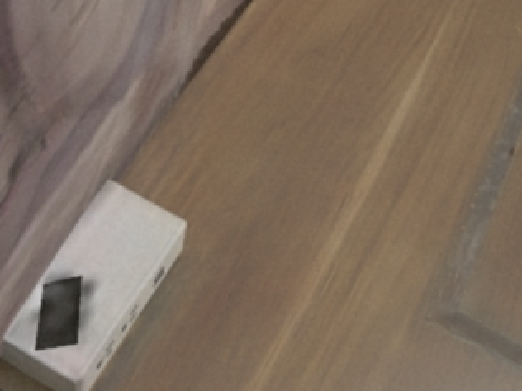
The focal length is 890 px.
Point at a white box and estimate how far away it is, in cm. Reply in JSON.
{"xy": [40, 339], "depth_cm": 58.0}
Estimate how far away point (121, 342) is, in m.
0.636
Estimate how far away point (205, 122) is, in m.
0.764
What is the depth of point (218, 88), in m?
0.789
